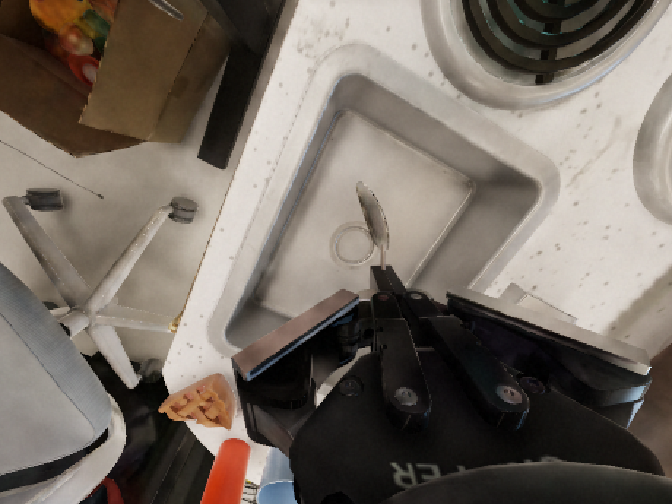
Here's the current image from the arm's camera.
width (the brown pie slice) (mm): 59
the brown pie slice camera range (mm): 242
depth of the red sauce bottle (mm): 247
